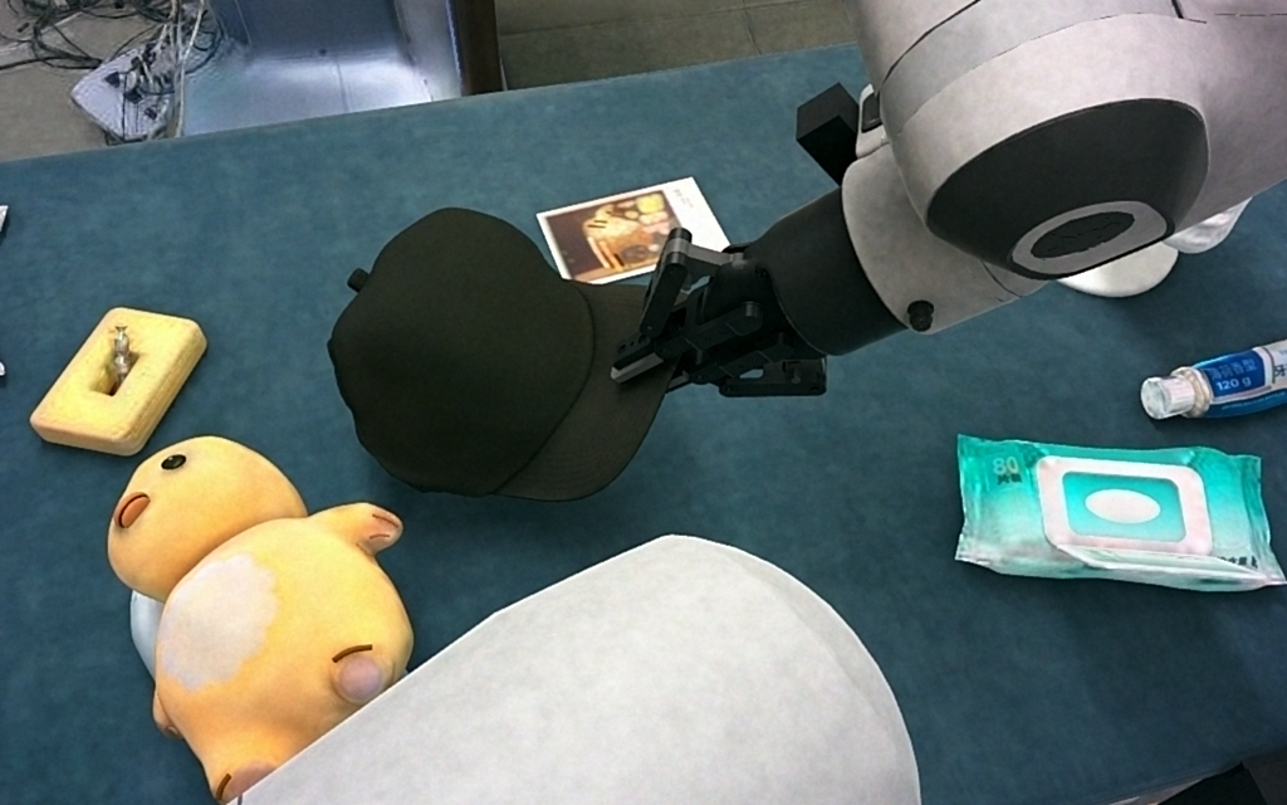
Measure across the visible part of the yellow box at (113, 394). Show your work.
Real size ≈ 11.4 cm
Endpoints: (75, 446), (171, 316)
Size in pixels = √((171 − 75)² + (446 − 316)²) = 162 px
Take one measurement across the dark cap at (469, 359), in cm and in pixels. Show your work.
Real size ≈ 18.6 cm
Endpoints: (349, 304), (643, 439)
Size in pixels = √((643 − 349)² + (439 − 304)²) = 324 px
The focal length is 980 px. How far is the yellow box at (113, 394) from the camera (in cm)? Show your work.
Depth = focal length × real size ÷ size in pixels = 980 × 11.4 ÷ 162 = 69.0 cm
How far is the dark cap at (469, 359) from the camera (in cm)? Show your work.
Depth = focal length × real size ÷ size in pixels = 980 × 18.6 ÷ 324 = 56.3 cm
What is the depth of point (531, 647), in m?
0.20
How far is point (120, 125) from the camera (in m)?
2.02
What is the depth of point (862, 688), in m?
0.20
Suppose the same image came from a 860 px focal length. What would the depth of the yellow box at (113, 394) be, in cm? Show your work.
Depth = focal length × real size ÷ size in pixels = 860 × 11.4 ÷ 162 = 60.5 cm
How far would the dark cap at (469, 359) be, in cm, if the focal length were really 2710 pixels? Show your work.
Depth = focal length × real size ÷ size in pixels = 2710 × 18.6 ÷ 324 = 155.6 cm
